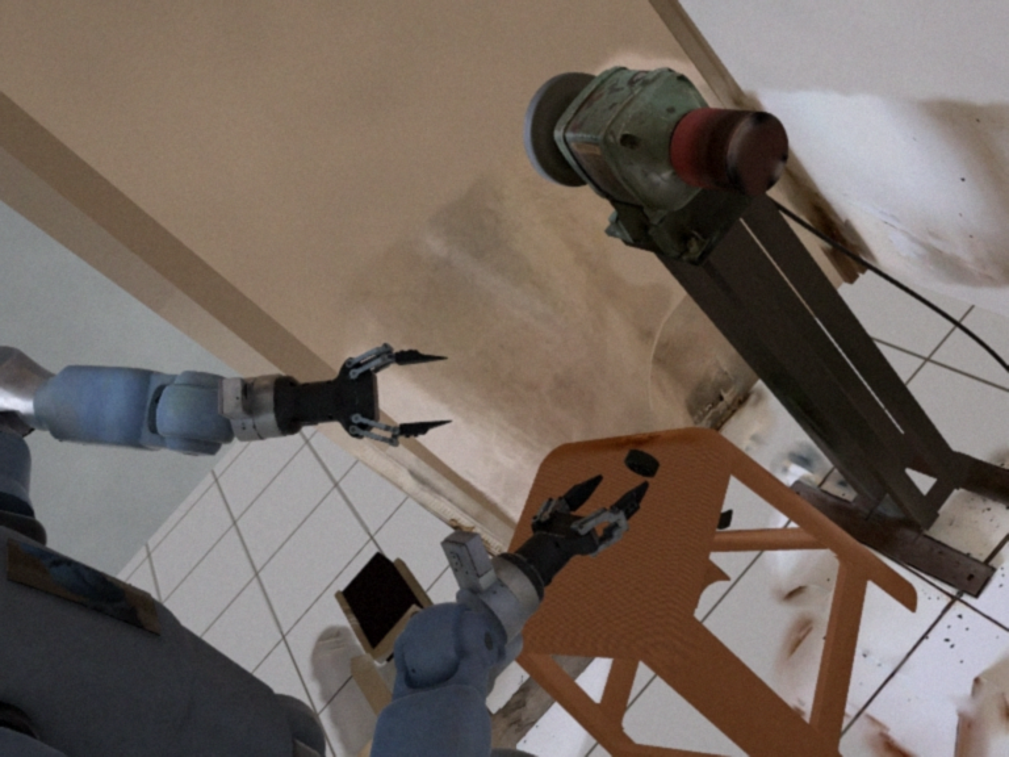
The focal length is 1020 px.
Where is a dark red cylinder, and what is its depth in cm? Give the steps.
Position in the image: (740, 157)
Edges: (670, 147), (788, 155)
Apparent size = √((788 - 670)² + (155 - 147)²) = 118 px
True size ≈ 11.6 cm
Depth = focal length · true size / apparent size = 1020 · 11.6 / 118 = 100.3 cm
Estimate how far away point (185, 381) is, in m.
1.176
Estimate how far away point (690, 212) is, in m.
1.128
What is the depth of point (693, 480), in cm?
118.1
